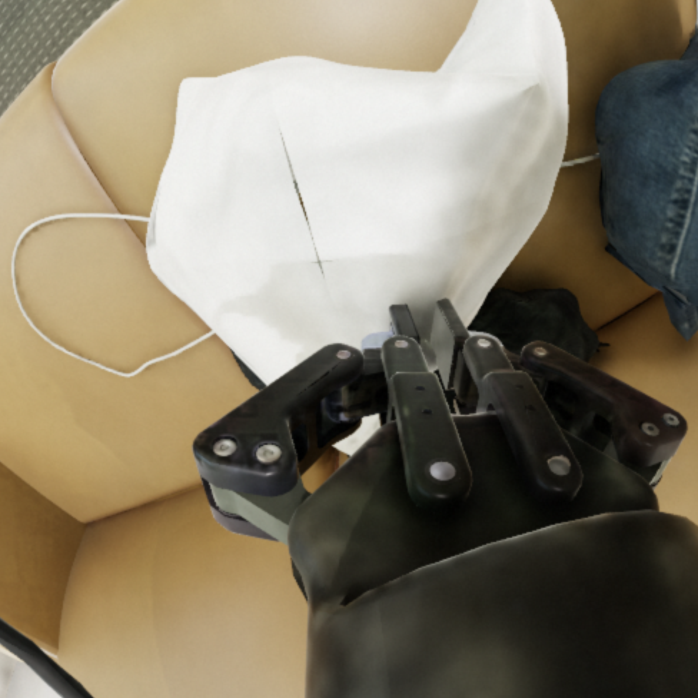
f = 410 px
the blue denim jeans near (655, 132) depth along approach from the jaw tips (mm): 69
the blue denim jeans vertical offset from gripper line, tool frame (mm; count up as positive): 97
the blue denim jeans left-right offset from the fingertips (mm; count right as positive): 166
